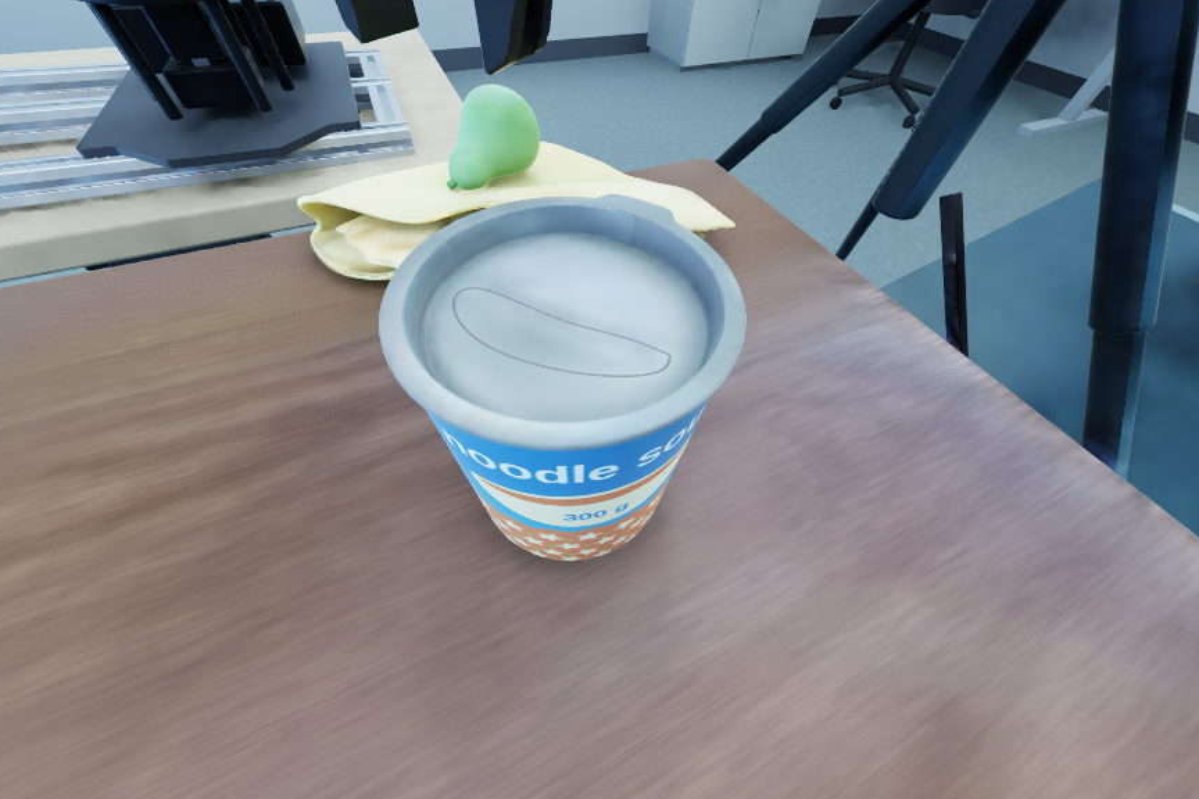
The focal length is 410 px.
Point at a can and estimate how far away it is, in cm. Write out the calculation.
Position in the image: (576, 319)
Edge pixels: (447, 444), (721, 257)
Apparent size = √((721 − 447)² + (444 − 257)²) = 332 px
True size ≈ 6.3 cm
Distance = focal length × true size ÷ apparent size = 410 × 6.3 ÷ 332 = 7.8 cm
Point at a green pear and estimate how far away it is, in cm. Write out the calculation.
Position in the image: (507, 121)
Edge pixels: (457, 137), (539, 137)
Apparent size = 539 − 457 = 82 px
True size ≈ 3.9 cm
Distance = focal length × true size ÷ apparent size = 410 × 3.9 ÷ 82 = 19.5 cm
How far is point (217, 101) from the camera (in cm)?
27.6
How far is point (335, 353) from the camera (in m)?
0.168
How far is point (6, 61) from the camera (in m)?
0.405
